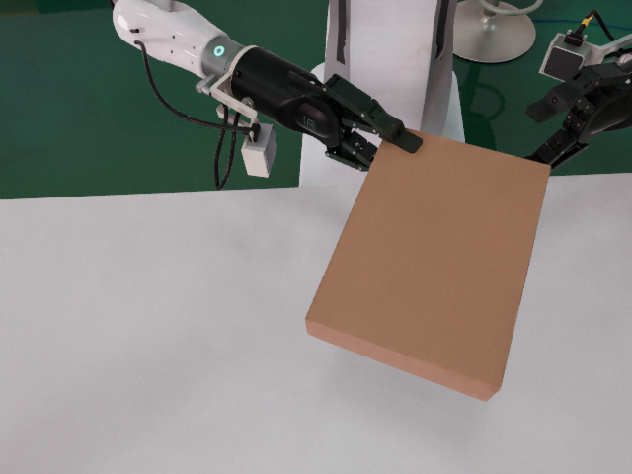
I'd like the distance from the camera to the small brown cardboard box at 422,234. Use millimeters. 490
Between the spot at pixel 244,233 and the spot at pixel 248,161, which is at greater depth? spot at pixel 244,233
Next: the spot at pixel 399,177 or the spot at pixel 197,17, which is closer to the camera? spot at pixel 399,177
Is the spot at pixel 451,370 more remote from the camera than the spot at pixel 580,336? True or false? false
how far the spot at pixel 580,336 from the small brown cardboard box at 422,234
Use millimeters. 335
How far from the camera would you say the spot at pixel 257,260 is in millimeters? 759
